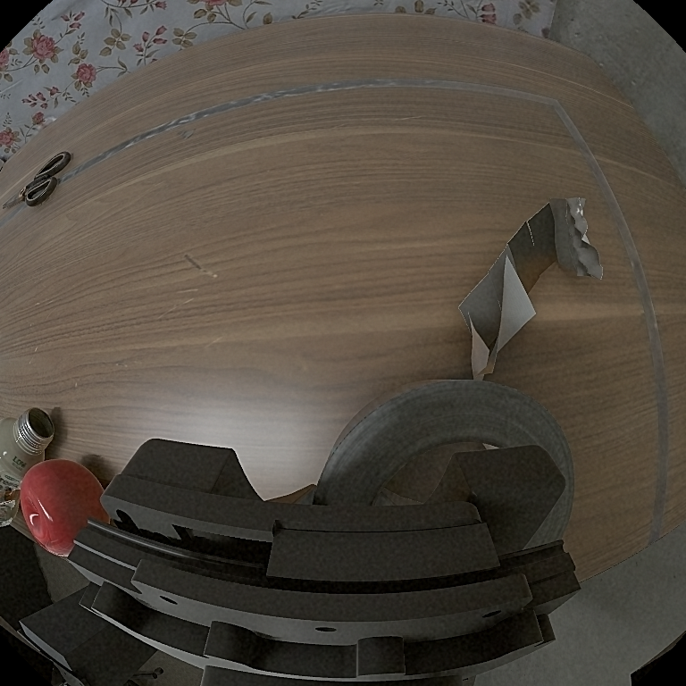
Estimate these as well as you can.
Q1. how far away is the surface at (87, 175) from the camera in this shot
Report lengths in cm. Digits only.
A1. 25.2

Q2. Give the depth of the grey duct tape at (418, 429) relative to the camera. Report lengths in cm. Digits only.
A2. 12.1

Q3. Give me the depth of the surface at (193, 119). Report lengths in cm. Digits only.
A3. 24.8

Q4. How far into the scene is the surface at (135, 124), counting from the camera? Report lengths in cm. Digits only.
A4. 26.2

